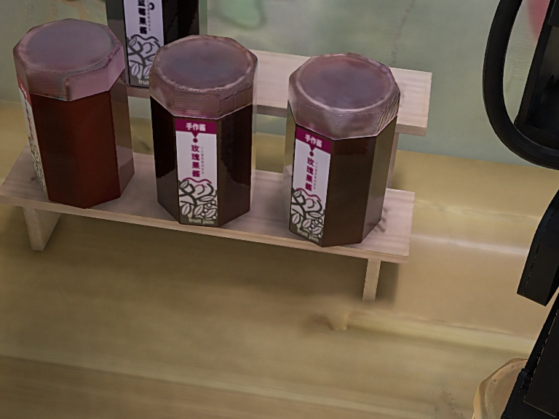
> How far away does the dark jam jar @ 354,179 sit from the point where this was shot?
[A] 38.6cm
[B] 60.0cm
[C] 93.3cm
B
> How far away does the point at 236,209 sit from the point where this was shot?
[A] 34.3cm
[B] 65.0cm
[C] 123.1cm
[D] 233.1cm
B
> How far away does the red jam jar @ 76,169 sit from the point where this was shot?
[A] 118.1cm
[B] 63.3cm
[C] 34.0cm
B
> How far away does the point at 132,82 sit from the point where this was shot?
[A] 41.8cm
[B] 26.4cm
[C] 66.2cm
C
